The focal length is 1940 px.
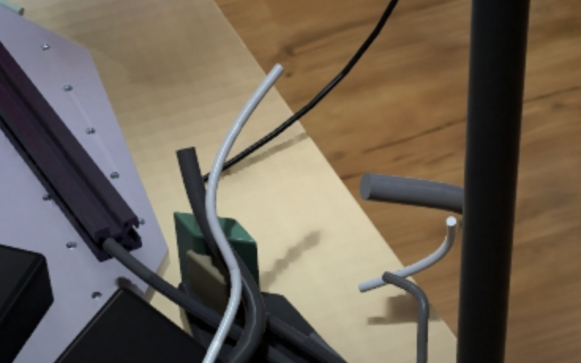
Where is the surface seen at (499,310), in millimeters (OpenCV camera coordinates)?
(99, 61, 919)

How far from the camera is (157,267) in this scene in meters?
1.05

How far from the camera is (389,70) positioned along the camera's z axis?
237.2 centimetres

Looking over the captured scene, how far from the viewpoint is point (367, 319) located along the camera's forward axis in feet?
3.41

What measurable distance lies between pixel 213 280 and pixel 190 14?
27.7 centimetres

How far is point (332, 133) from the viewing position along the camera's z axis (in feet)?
7.55

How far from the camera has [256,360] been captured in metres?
0.98

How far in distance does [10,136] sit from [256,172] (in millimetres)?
143

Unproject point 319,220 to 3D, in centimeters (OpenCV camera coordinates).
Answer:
(1.6, 2.2, 109.0)

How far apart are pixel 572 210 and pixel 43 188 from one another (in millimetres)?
1198

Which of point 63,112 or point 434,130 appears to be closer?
point 63,112

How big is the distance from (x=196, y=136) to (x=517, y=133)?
1.109 ft

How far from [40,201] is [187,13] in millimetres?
188

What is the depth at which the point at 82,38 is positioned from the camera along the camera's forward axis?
3.946ft

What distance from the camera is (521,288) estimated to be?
6.974ft

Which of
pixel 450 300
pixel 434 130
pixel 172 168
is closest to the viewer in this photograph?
pixel 172 168

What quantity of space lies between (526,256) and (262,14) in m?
0.51

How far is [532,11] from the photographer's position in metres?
2.44

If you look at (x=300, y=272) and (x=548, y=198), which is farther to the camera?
(x=548, y=198)

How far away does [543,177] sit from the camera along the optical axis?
223.9 centimetres

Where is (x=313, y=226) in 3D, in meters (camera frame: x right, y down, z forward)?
(0.013, 0.025, 1.087)

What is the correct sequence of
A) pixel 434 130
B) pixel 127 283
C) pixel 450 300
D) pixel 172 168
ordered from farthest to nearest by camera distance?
pixel 434 130, pixel 450 300, pixel 172 168, pixel 127 283

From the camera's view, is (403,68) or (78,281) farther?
(403,68)
